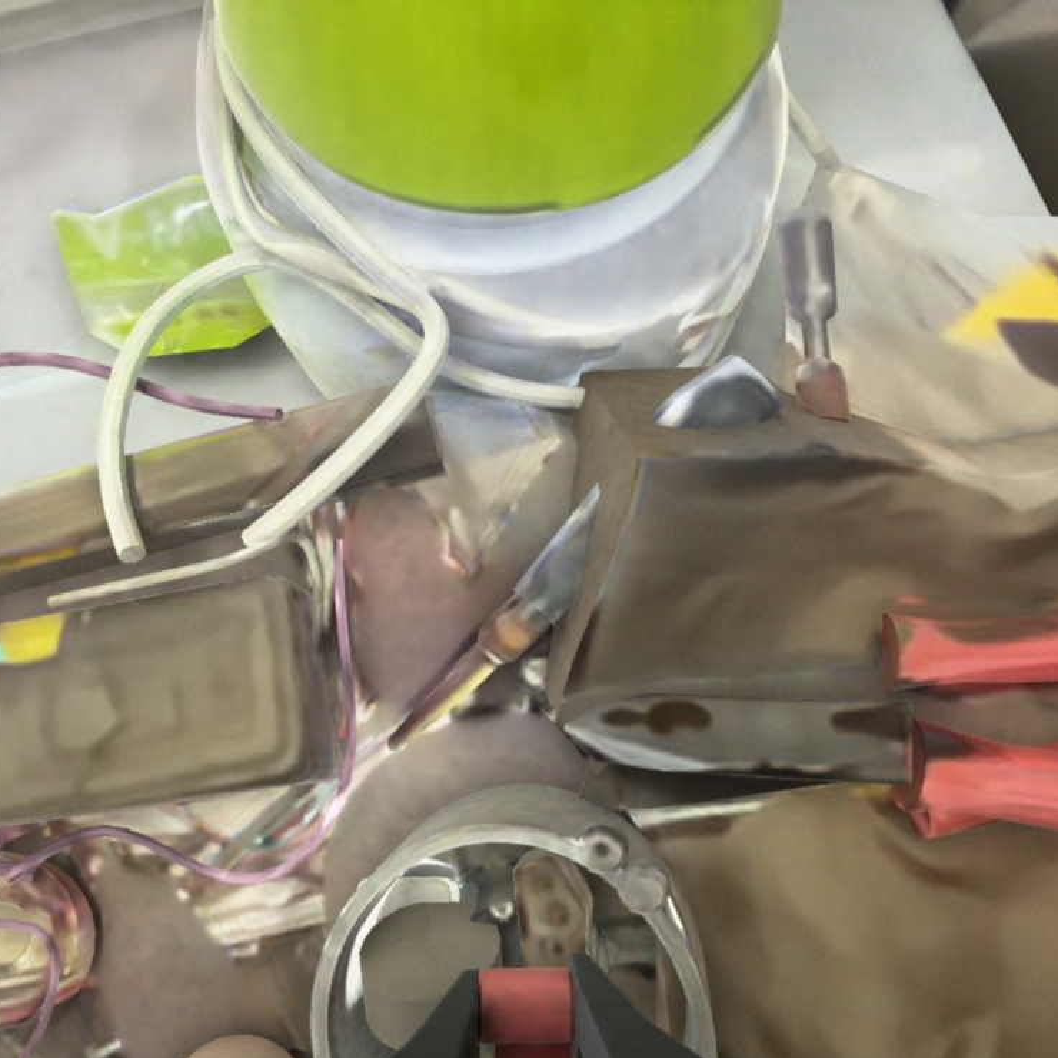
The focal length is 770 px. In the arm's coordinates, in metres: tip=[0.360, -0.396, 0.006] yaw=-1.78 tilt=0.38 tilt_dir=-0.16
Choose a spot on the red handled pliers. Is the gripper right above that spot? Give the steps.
Red handled pliers: at (662, 727)
Spot straight below the gripper: (527, 940)
Gap right in the picture: about 0.031 m
Gap up in the picture: about 0.045 m
Picture right, in the arm's axes = (cos(yaw), sin(yaw)) = (cos(-1.78), sin(-1.78)) = (-0.208, -0.978)
Picture up, in the arm's axes = (-sin(yaw), cos(yaw)) = (0.978, -0.208)
Move = gap right * picture right + gap up * picture up = 0.031 * (-0.208, -0.978) + 0.045 * (0.978, -0.208) = (0.038, -0.040) m
Goal = tip + move = (0.360, -0.396) + (0.038, -0.040) = (0.398, -0.436) m
Length of the move = sqrt(0.038^2 + (-0.040)^2) = 0.055 m
Lined up (within 0.02 m)? 0.055 >= 0.02, so no
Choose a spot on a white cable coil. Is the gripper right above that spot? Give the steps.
White cable coil: at (296, 188)
Spot straight below the gripper: (527, 940)
Gap right in the picture: about -0.057 m
Gap up in the picture: about 0.175 m
Picture right, in the arm's axes = (cos(yaw), sin(yaw)) = (cos(-1.78), sin(-1.78)) = (-0.208, -0.978)
Picture up, in the arm's axes = (-sin(yaw), cos(yaw)) = (0.978, -0.208)
Move = gap right * picture right + gap up * picture up = -0.057 * (-0.208, -0.978) + 0.175 * (0.978, -0.208) = (0.183, 0.019) m
Goal = tip + move = (0.360, -0.396) + (0.183, 0.019) = (0.543, -0.377) m
Length of the move = sqrt(0.183^2 + 0.019^2) = 0.184 m
Lined up (within 0.02 m)? 0.184 >= 0.02, so no
